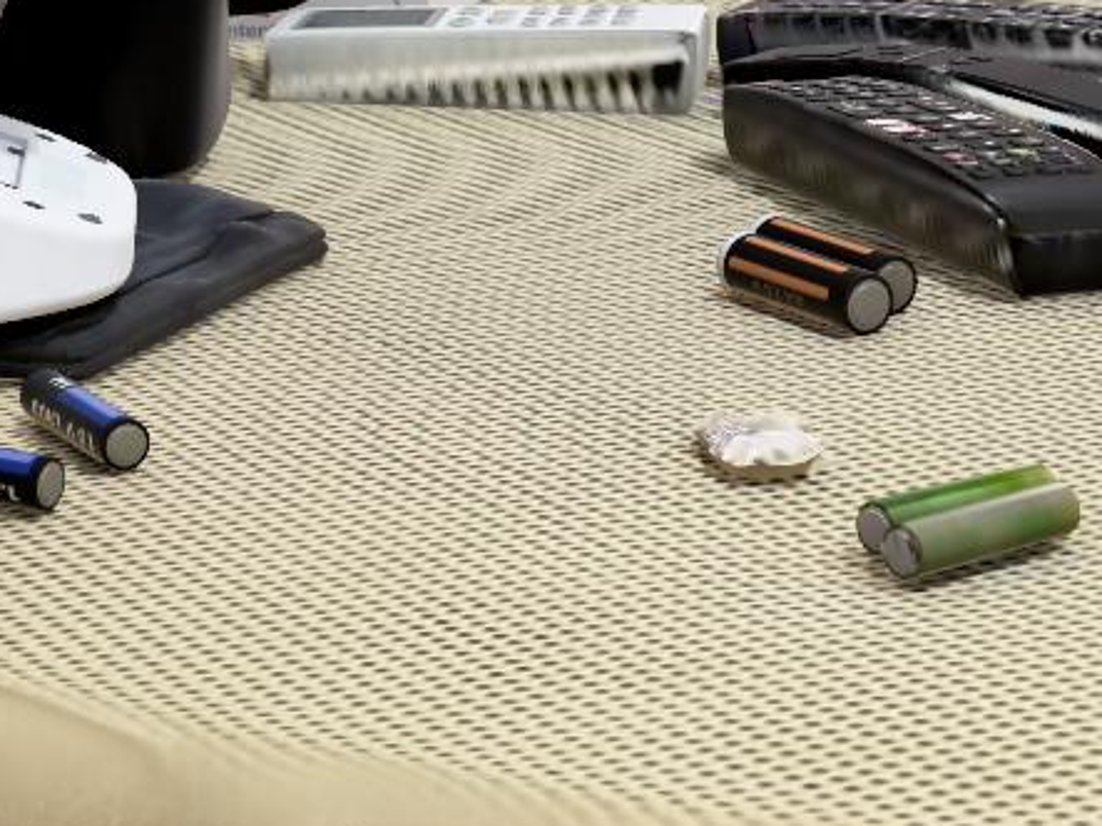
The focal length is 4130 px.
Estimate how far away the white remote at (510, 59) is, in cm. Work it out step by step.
Actual size: about 12.6 cm
Opposite edges: (264, 59), (708, 59)
Size in the image = 708 - 264 = 444 px
Distance from the camera = focal length * actual size / size in the image = 4130 * 12.6 / 444 = 117.2 cm
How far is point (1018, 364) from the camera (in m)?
0.886
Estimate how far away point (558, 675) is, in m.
0.683
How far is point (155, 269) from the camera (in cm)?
92.3
